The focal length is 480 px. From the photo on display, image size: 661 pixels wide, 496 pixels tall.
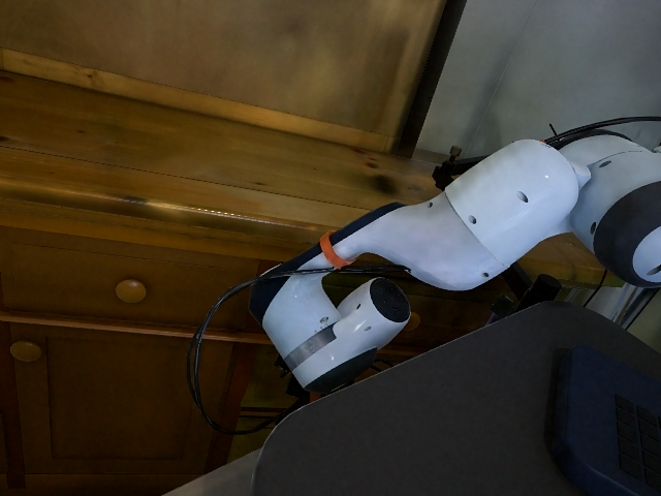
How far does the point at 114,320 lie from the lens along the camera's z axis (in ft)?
2.71

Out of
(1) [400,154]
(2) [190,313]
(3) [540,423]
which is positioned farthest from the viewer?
(1) [400,154]

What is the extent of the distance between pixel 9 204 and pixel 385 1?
2.472 feet

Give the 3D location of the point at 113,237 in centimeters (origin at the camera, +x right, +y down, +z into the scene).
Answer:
(-33.6, -1.7, 74.1)

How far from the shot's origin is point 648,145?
1.36 metres

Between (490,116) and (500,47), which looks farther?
(490,116)

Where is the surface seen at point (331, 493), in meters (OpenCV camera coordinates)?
(0.000, 0.156, 0.304)

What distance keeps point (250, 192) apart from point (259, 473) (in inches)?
20.59

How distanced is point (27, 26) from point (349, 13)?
0.59 metres

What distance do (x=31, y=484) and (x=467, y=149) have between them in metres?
1.29

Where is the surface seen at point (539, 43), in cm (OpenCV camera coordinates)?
(49.8, -48.6, 114.0)

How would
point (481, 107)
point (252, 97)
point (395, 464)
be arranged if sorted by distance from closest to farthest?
point (395, 464)
point (252, 97)
point (481, 107)

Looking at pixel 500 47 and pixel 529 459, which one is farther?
pixel 500 47

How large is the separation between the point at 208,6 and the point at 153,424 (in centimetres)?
84.1

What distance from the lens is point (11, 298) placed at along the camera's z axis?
2.522 ft

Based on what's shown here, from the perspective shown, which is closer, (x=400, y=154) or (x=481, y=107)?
(x=400, y=154)

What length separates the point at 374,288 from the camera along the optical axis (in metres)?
0.63

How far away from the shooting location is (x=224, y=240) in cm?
76.0

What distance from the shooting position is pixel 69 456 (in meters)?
1.02

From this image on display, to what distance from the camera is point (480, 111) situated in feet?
3.98

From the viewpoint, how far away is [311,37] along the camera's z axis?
956 mm

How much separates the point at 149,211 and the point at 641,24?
1.22m

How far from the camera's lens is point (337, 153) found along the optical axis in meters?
1.02
